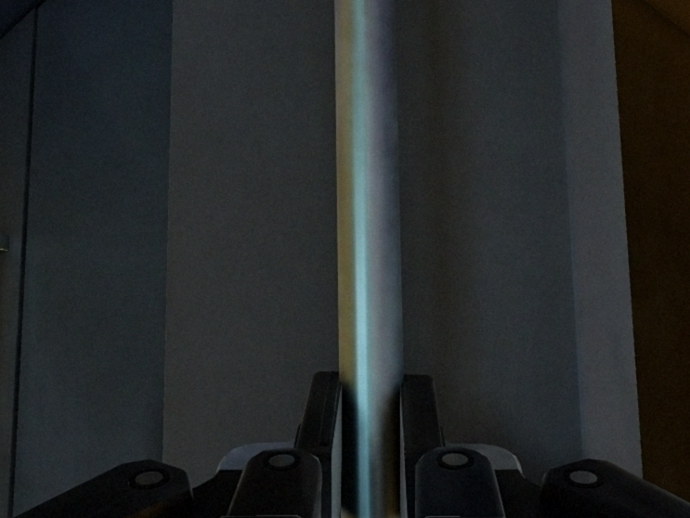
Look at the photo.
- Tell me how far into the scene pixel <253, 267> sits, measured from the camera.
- 24.9 cm
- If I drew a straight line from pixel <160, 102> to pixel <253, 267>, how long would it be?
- 23.6 cm
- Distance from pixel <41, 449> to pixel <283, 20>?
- 36.0 cm
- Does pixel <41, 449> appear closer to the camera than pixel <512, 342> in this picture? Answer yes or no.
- No
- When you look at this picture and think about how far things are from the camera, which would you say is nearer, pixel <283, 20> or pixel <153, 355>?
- Pixel <283, 20>
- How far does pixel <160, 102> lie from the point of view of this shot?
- 45.7 cm
